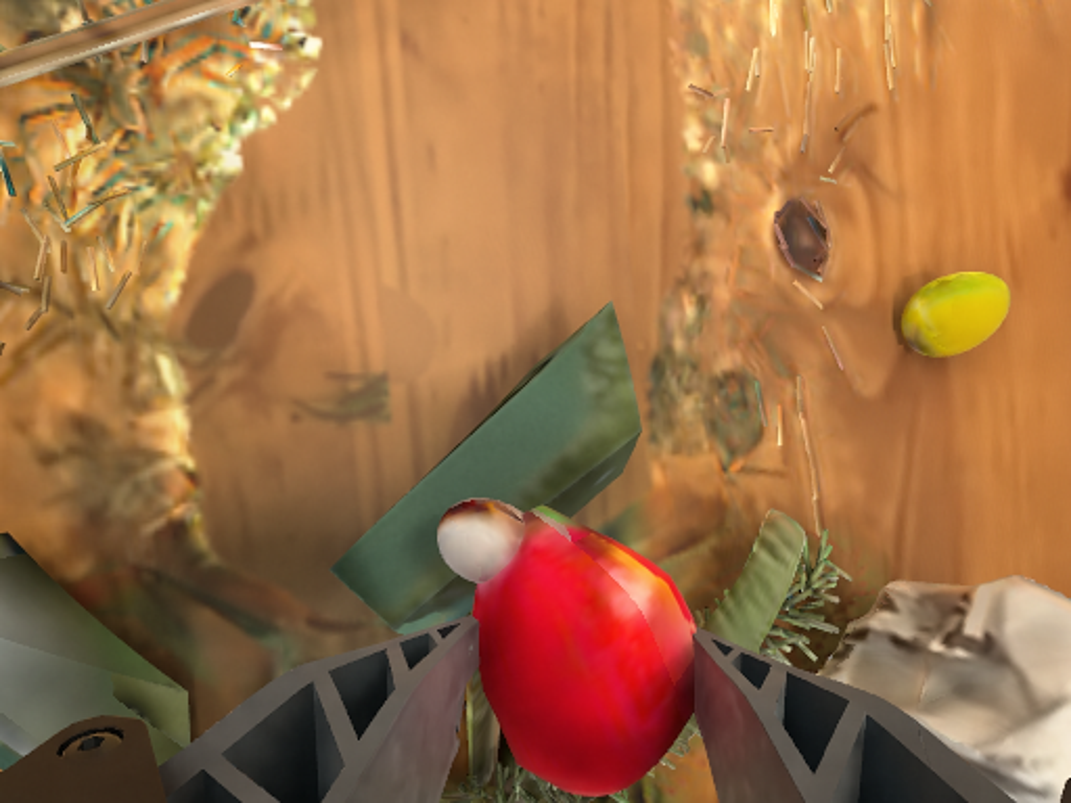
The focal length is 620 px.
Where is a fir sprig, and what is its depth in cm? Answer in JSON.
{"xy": [754, 622], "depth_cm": 15.8}
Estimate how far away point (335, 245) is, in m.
0.161
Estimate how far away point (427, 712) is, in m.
0.077
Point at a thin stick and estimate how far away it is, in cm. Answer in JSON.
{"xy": [122, 30], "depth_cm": 13.4}
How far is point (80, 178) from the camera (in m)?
0.146
